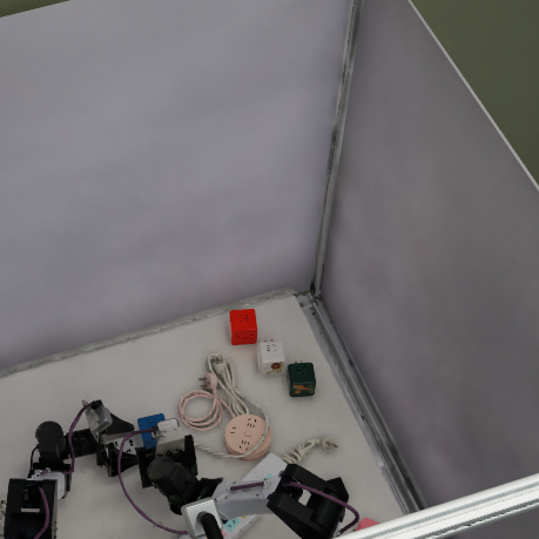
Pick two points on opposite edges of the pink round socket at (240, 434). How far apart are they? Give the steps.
True size: about 8.1 cm
Opposite edges: (224, 433), (261, 436)
Size in pixels = sqrt((261 - 224)^2 + (436 - 433)^2) = 37 px
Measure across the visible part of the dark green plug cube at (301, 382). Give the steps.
True size: about 8.0 cm
Opposite edges: (301, 360), (301, 396)
Size in pixels = 396 - 360 = 36 px
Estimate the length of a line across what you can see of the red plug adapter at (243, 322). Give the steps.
True size: about 8.1 cm
Opposite edges: (243, 310), (243, 344)
Size in pixels = 344 - 310 = 34 px
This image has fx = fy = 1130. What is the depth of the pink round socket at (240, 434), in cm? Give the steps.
Depth = focal length * true size / size in pixels = 1130 * 8.1 / 37 = 247.4 cm
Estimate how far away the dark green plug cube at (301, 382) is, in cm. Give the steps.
Depth = focal length * true size / size in pixels = 1130 * 8.0 / 36 = 251.1 cm
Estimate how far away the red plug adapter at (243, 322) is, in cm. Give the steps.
Depth = focal length * true size / size in pixels = 1130 * 8.1 / 34 = 269.2 cm
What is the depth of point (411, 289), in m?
2.189
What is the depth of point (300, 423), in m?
2.510
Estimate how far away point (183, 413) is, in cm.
252.2
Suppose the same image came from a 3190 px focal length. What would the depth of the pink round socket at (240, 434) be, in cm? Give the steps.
Depth = focal length * true size / size in pixels = 3190 * 8.1 / 37 = 698.4 cm
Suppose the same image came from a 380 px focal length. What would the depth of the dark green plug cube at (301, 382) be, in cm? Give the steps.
Depth = focal length * true size / size in pixels = 380 * 8.0 / 36 = 84.4 cm
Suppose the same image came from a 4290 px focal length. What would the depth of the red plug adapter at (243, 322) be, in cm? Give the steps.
Depth = focal length * true size / size in pixels = 4290 * 8.1 / 34 = 1022.0 cm
